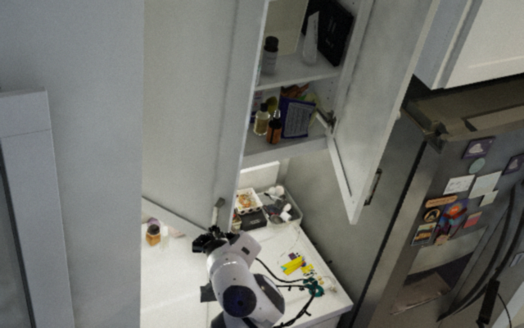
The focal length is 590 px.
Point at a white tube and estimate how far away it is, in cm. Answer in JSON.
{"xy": [312, 47], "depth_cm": 184.0}
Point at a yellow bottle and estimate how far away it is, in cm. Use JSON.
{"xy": [264, 120], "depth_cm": 193.9}
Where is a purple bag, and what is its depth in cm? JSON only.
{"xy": [296, 126], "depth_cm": 197.0}
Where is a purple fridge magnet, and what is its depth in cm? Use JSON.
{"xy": [472, 152], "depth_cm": 164.0}
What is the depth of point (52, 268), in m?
1.162
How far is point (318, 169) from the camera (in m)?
2.230
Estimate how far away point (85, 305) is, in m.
1.311
